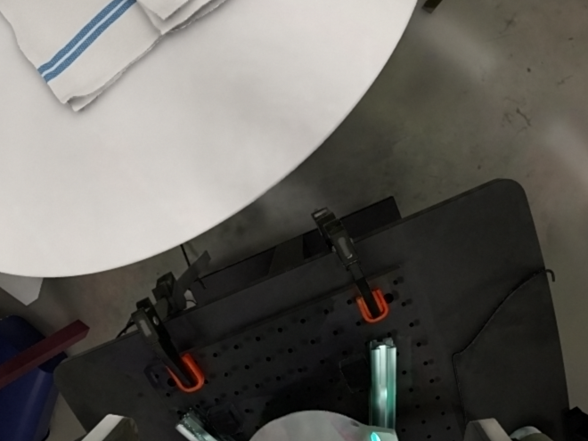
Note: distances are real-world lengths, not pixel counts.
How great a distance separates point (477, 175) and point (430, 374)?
0.88 meters

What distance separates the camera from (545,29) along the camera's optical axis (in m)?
1.09

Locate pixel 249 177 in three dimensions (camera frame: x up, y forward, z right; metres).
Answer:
(0.042, 0.409, -0.044)

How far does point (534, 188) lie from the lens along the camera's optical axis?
1148 millimetres

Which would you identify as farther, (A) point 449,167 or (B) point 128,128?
(A) point 449,167

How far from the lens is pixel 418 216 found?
41.2 cm

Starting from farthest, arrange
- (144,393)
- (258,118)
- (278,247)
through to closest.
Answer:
1. (278,247)
2. (144,393)
3. (258,118)

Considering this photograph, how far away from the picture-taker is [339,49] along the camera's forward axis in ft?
1.29

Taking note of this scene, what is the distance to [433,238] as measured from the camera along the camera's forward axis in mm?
415

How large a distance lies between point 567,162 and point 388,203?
64.6cm

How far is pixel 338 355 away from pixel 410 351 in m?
0.08

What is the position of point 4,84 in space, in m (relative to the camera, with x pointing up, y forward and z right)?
(0.165, 0.400, -0.348)

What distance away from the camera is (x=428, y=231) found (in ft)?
1.36

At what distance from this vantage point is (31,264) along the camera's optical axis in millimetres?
422

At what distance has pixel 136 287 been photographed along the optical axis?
3.930ft

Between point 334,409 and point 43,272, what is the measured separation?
368mm
